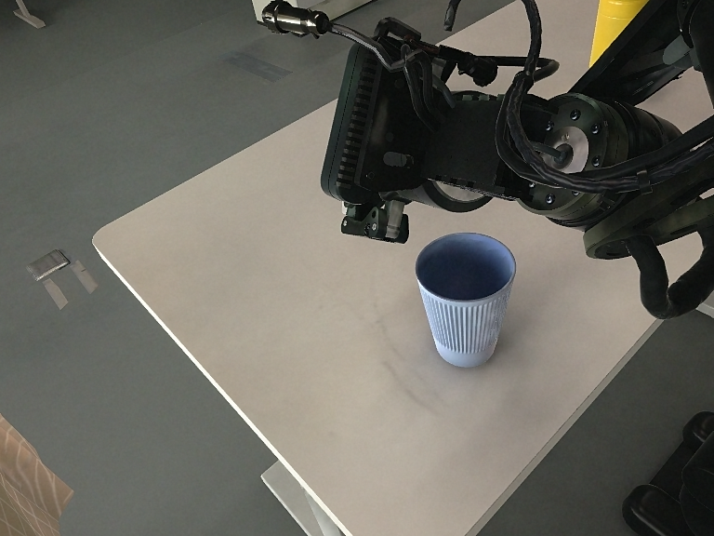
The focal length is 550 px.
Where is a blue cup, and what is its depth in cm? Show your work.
Pixel: (484, 280)
Endpoints: (442, 357), (474, 232)
Span in the image = sqrt((474 - 442)^2 + (357 - 232)^2) = 129 px
Physical span ≈ 11.8 cm
Depth = focal length * physical span / span in the image = 550 * 11.8 / 129 = 50.3 cm
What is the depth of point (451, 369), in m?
0.509
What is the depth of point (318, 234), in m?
0.676
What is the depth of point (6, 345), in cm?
167.1
